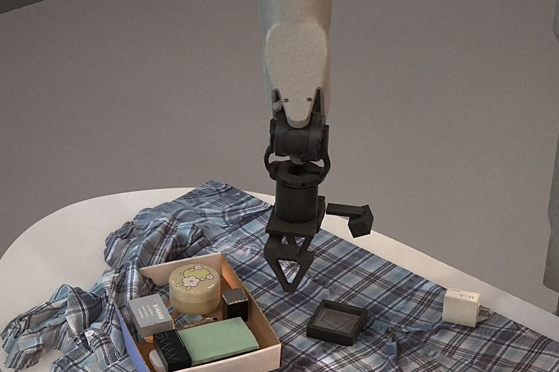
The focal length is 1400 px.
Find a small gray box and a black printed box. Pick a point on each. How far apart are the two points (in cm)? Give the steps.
Small gray box: at (152, 315), depth ~ 194.9 cm
Black printed box: at (171, 339), depth ~ 191.8 cm
Gap across the image ~ 4.3 cm
Depth gap = 194.9 - 191.8 = 3.1 cm
Distance = sqrt(gap across the image**2 + depth gap**2) = sqrt(4.3**2 + 3.1**2) = 5.3 cm
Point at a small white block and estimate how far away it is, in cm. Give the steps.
Pixel: (469, 302)
Edge pixels: (462, 324), (469, 291)
Apparent span = sqrt((469 - 462)**2 + (324 - 291)**2) = 34 px
Actual span ~ 5.0 cm
Distance = focal length * actual span / apparent span = 1400 * 5.0 / 34 = 205.9 cm
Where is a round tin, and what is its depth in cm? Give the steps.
Pixel: (188, 310)
Edge pixels: (171, 305), (218, 302)
Apparent span = sqrt((218 - 171)**2 + (305 - 302)**2) = 47 px
Actual span ~ 6.9 cm
Distance = focal length * actual span / apparent span = 1400 * 6.9 / 47 = 205.5 cm
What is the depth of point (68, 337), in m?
1.953
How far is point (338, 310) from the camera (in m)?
2.031
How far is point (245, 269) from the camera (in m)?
2.127
